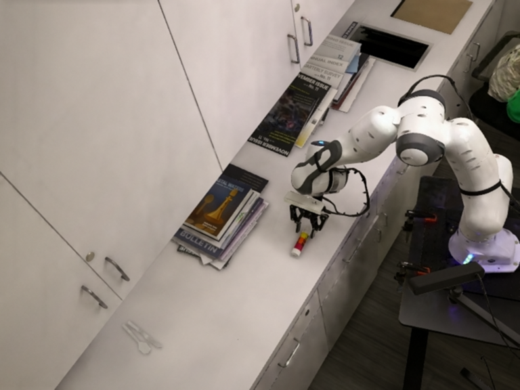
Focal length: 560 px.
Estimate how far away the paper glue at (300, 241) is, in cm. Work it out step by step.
Actual size ≈ 9.0 cm
Opposite edges: (294, 255), (305, 233)
Size in the image = √((305 - 294)² + (255 - 233)²) = 25 px
Depth = focal length × actual size / size in the image = 560 × 9.0 / 25 = 201.6 cm
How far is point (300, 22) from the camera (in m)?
1.665
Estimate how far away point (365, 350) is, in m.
2.608
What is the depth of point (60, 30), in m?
0.952
